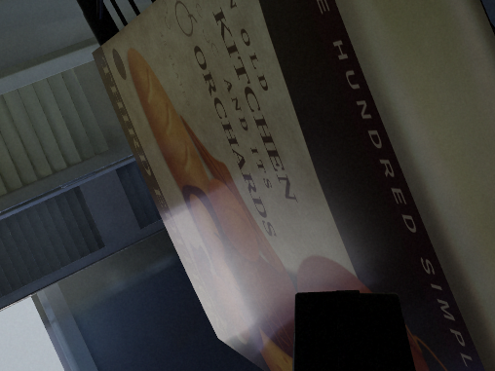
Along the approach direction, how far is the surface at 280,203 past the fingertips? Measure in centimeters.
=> 8.6
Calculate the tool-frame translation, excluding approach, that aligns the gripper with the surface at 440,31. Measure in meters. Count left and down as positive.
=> (-0.019, -0.024)
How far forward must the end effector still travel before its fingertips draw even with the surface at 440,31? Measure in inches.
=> 2.0
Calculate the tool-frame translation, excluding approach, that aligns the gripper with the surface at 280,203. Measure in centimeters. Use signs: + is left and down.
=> (0.8, 2.8)
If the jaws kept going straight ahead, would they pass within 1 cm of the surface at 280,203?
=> nope
